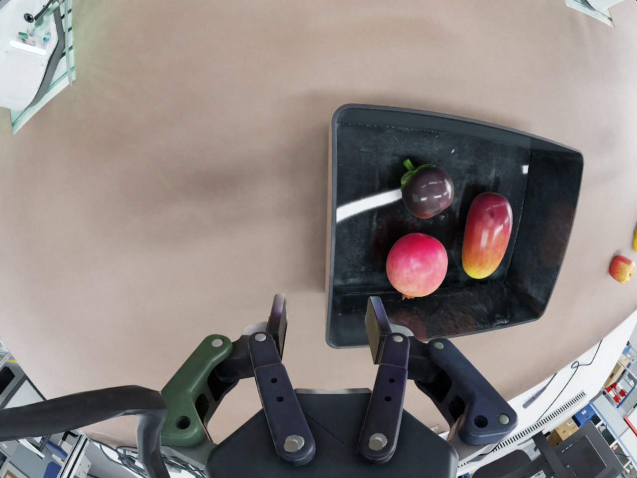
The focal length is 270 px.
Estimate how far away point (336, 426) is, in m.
0.077
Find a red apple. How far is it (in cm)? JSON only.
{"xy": [619, 273], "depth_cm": 37.2}
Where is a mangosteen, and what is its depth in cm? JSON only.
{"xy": [435, 185], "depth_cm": 26.6}
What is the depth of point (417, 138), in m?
0.304
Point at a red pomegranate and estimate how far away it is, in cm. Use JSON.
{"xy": [417, 253], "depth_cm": 29.0}
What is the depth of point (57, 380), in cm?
46.1
